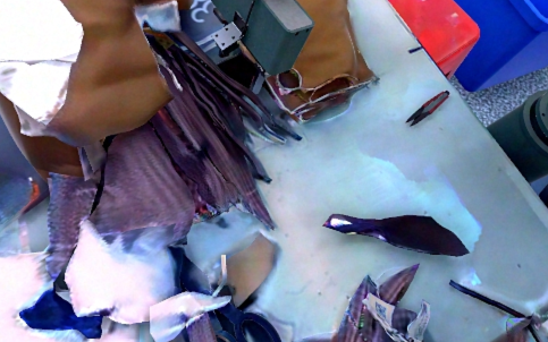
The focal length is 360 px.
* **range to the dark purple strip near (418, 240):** 51.9 cm.
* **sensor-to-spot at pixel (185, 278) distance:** 46.5 cm.
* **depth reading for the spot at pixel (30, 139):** 39.2 cm.
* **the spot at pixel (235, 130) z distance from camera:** 54.5 cm.
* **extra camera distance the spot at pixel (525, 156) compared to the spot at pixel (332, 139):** 15.9 cm.
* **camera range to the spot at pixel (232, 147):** 50.8 cm.
